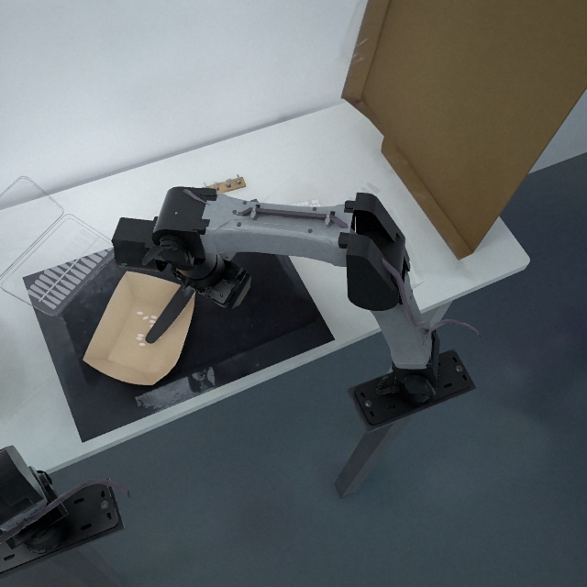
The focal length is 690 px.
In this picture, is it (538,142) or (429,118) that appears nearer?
(538,142)

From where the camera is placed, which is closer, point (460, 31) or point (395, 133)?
point (460, 31)

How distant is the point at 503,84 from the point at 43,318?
85.9 centimetres

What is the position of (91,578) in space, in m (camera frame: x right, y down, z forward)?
(-0.396, 0.558, 1.352)

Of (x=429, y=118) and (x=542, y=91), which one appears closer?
(x=542, y=91)

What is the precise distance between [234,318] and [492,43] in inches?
24.59

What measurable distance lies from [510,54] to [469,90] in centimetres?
12.0

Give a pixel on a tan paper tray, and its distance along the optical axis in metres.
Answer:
(111,335), 1.164 metres

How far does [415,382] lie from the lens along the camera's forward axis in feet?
3.424

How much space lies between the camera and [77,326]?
118.3 cm

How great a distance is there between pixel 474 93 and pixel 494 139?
3.48 inches

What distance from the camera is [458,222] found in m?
1.338

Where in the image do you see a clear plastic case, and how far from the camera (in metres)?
(22, 224), 1.240 metres

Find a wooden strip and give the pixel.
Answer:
[221, 189]

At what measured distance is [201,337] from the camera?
3.919 ft

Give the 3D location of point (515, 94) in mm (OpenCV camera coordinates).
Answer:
(353, -315, 1096)

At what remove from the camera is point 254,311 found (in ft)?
4.033

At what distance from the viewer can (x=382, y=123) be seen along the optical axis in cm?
147.0

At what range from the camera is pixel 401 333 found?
96.1 cm

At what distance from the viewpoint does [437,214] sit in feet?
4.495
